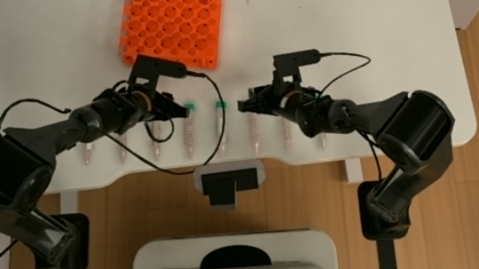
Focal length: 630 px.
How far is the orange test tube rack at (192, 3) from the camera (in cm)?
135.0
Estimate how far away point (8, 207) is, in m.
0.80
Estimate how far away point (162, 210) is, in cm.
200.9
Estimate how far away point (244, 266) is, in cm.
157.4
